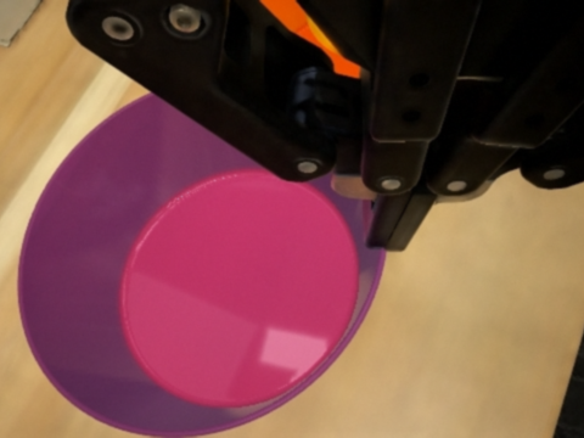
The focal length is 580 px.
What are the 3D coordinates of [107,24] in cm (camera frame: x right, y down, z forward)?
(-2.6, -2.7, 8.0)

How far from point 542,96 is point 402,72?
23 mm

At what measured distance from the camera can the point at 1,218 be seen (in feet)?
1.033

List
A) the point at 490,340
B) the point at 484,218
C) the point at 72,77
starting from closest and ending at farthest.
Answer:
the point at 490,340, the point at 484,218, the point at 72,77

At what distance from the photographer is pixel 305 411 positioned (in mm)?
237

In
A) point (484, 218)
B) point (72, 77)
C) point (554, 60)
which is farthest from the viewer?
point (72, 77)

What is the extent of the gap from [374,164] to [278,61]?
30 mm

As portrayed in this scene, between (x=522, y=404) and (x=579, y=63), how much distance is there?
17.5cm

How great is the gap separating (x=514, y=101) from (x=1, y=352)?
0.889 ft

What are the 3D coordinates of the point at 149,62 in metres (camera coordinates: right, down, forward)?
(-0.022, -0.024, 0.088)

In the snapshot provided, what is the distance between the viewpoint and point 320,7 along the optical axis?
82mm

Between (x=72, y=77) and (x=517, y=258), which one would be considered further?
(x=72, y=77)

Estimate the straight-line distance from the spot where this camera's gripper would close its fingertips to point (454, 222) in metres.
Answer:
0.104

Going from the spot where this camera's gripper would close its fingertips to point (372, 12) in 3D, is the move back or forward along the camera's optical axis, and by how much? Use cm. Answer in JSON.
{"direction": "back", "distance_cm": 8.6}

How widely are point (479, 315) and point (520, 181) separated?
0.066m

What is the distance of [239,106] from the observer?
0.098 m

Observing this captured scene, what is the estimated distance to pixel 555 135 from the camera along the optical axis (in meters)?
0.116

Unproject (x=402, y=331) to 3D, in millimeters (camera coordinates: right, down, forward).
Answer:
(46, 47, 244)

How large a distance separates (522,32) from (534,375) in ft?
0.579

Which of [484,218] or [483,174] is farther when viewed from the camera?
[484,218]

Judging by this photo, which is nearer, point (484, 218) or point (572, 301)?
point (572, 301)

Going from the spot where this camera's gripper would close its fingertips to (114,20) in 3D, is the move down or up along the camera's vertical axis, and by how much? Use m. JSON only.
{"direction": "up", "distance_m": 0.028}

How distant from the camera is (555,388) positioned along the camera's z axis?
22.3cm

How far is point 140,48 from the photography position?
0.278ft

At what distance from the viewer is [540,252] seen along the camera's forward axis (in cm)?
24.7

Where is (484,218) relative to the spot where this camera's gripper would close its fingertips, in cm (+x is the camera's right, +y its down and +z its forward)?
(6.0, -0.1, 9.0)

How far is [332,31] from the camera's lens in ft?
0.286
